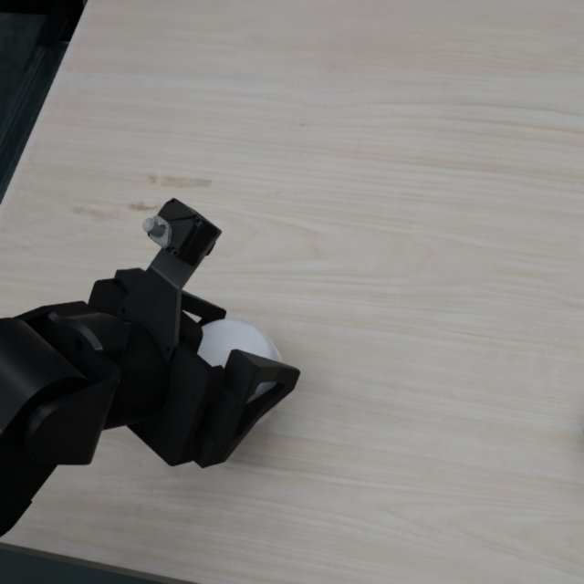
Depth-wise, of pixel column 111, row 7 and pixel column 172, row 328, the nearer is pixel column 172, row 328.
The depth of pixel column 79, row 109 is 114.3 centimetres.
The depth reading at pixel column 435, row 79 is 105.5 centimetres.
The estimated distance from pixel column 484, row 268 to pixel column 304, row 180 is 15.4 centimetres.
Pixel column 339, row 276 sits 99.8 centimetres from the camera.
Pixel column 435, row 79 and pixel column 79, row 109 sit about 27.9 centimetres from each other.
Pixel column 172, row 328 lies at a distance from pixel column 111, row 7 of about 45.7 centimetres.
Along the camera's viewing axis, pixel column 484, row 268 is 96.7 centimetres out.
